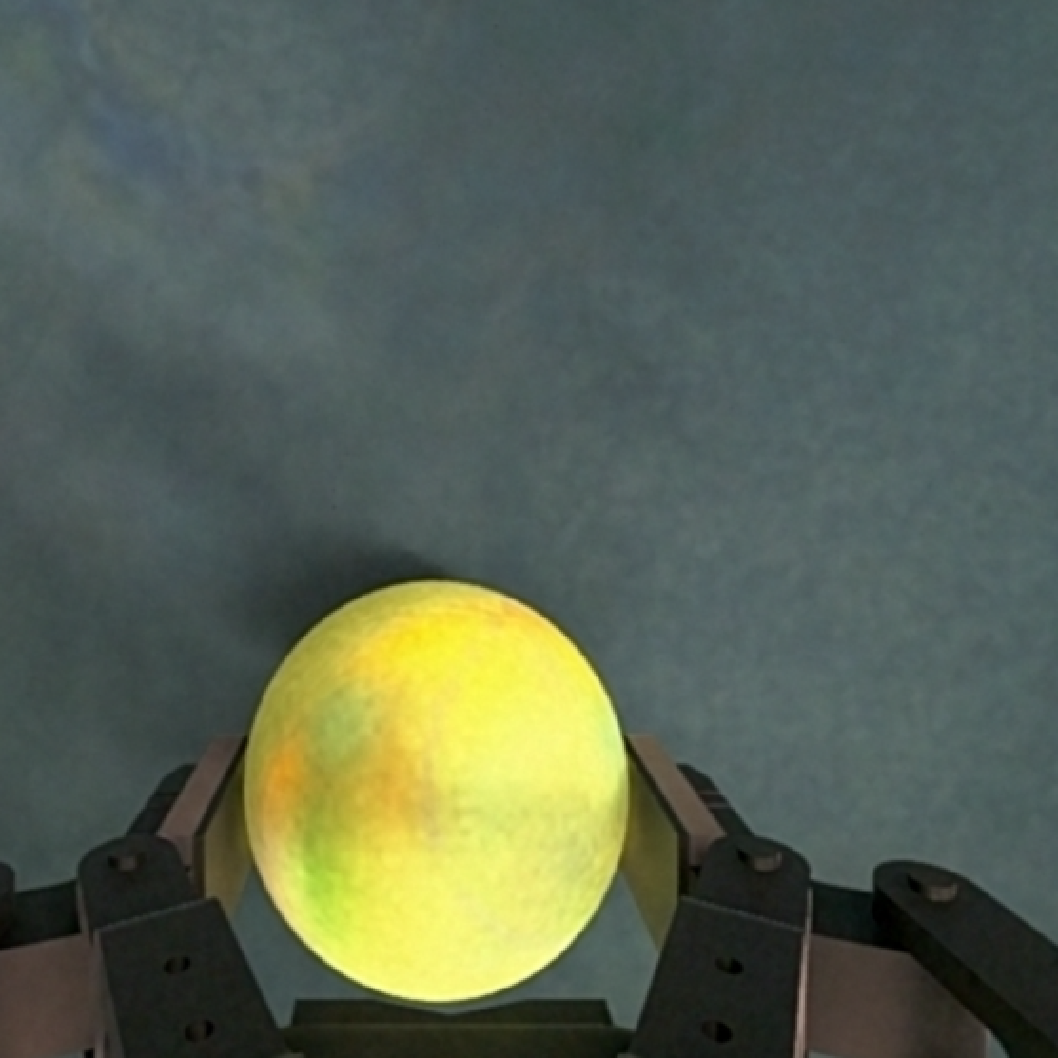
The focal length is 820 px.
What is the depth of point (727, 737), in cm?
17.8
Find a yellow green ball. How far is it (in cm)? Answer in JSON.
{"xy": [450, 760], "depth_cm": 11.4}
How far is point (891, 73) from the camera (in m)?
0.174
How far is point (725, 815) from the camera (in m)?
0.124
